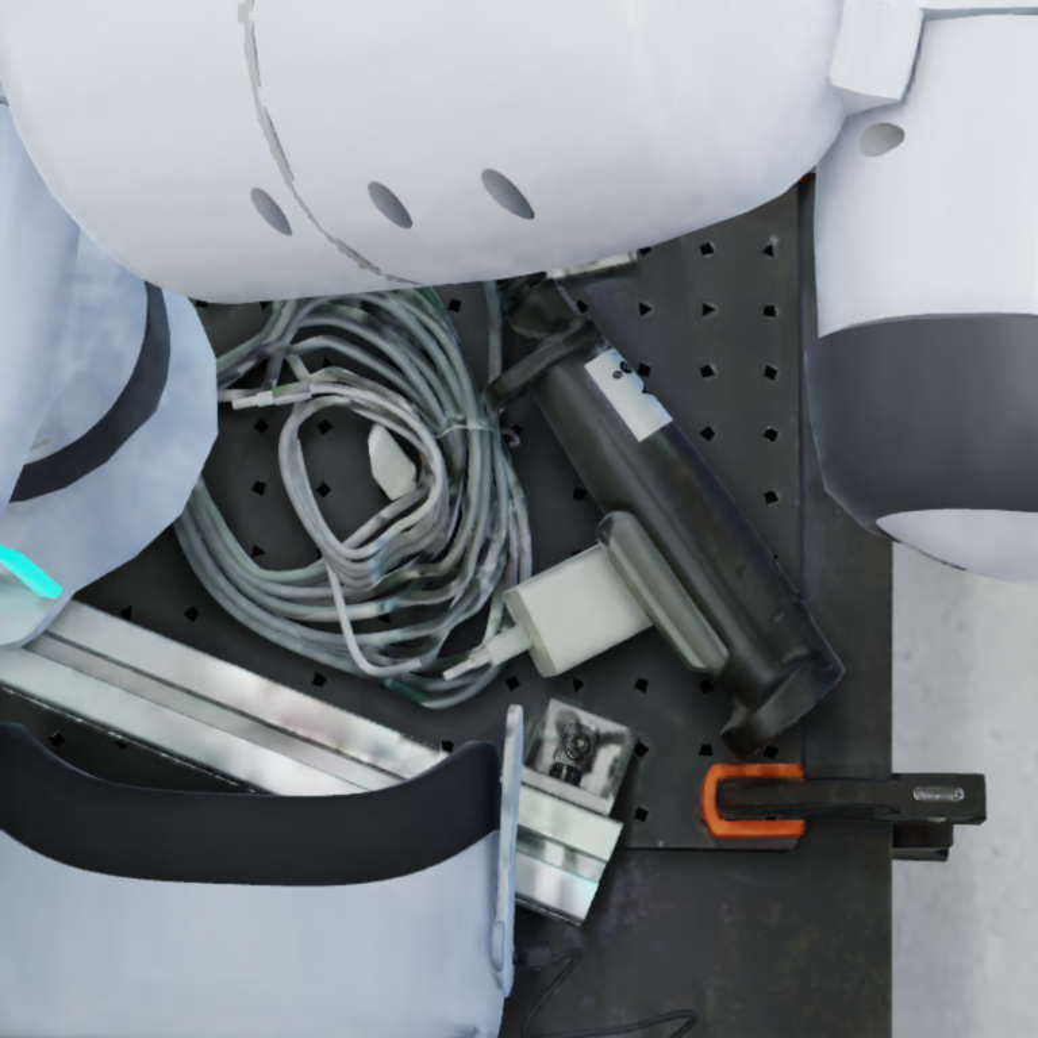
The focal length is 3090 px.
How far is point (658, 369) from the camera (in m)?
1.233
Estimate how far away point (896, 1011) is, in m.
1.907
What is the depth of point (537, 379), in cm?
118.4
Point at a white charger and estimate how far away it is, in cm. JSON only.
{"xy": [575, 602], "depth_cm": 118.5}
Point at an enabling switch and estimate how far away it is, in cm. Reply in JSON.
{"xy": [648, 475], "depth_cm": 117.5}
